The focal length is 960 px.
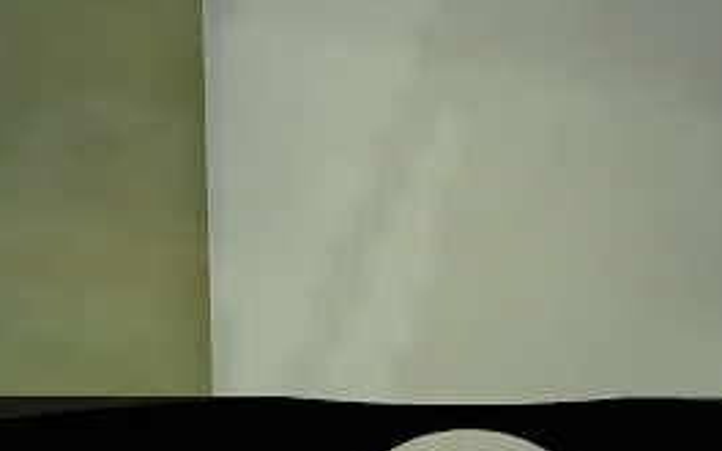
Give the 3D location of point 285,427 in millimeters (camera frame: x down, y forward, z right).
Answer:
(4, 18, -1)

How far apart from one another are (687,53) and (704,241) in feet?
0.078

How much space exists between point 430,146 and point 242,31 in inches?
1.18

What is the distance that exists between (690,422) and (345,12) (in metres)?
0.114

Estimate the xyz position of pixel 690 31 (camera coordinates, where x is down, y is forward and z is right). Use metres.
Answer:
(-0.024, 0.115, 0.040)

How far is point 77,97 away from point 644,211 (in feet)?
0.260

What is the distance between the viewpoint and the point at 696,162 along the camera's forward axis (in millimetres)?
117

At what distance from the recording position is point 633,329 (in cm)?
12.1

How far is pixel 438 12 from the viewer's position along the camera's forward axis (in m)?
0.123

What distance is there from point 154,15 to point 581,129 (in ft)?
0.199

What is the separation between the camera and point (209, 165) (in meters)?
0.135

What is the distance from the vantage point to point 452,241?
0.127 meters

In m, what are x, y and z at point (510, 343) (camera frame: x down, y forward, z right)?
(0.016, 0.126, 0.020)

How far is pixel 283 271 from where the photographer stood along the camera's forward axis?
0.440 feet

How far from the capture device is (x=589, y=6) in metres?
0.118

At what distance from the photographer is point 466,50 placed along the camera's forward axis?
0.404ft

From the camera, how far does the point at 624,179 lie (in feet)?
0.391
